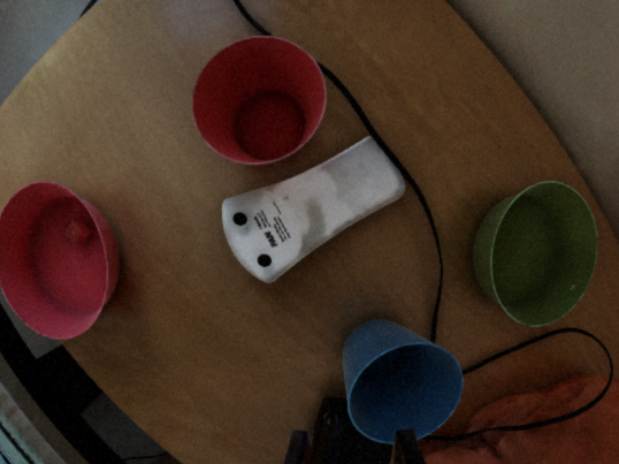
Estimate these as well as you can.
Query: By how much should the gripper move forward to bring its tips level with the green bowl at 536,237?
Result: about 18.0 centimeters
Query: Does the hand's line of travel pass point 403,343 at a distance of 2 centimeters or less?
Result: no
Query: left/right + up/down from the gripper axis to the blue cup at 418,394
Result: right: 5.3 centimeters, then down: 4.2 centimeters
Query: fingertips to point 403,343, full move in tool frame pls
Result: right: 3.2 centimeters, then up: 1.8 centimeters, then forward: 7.9 centimeters
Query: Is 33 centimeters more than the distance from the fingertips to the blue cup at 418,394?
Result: yes
